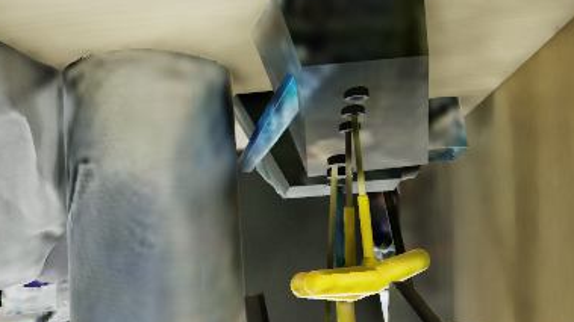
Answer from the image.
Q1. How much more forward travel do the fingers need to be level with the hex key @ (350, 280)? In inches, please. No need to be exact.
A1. 2 inches

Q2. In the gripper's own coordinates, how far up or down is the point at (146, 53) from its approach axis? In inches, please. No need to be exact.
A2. up by 3 inches

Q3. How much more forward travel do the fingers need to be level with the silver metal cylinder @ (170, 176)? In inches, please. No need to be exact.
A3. 4 inches

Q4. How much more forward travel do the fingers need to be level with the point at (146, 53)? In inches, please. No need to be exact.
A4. 4 inches

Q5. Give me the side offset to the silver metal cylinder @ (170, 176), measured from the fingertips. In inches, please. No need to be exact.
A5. left by 2 inches

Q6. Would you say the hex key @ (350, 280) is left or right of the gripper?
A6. right

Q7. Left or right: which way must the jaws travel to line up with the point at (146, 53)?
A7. left

